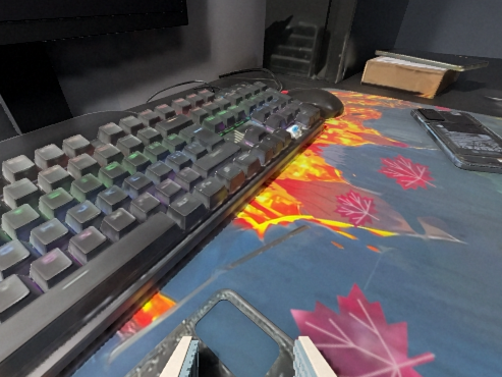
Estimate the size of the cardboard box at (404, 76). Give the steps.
Physical size ≈ 15.1 cm
Edges: (364, 68), (448, 85)
Size in pixels = sqrt((448 - 364)^2 + (85 - 68)^2) = 86 px
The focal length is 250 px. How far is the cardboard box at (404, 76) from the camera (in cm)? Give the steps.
Depth = focal length * physical size / size in pixels = 250 * 15.1 / 86 = 43.9 cm
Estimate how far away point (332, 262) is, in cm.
16.4
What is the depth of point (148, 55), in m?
0.404
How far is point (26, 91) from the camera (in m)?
0.282
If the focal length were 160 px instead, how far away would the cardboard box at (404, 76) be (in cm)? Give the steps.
Depth = focal length * physical size / size in pixels = 160 * 15.1 / 86 = 28.1 cm
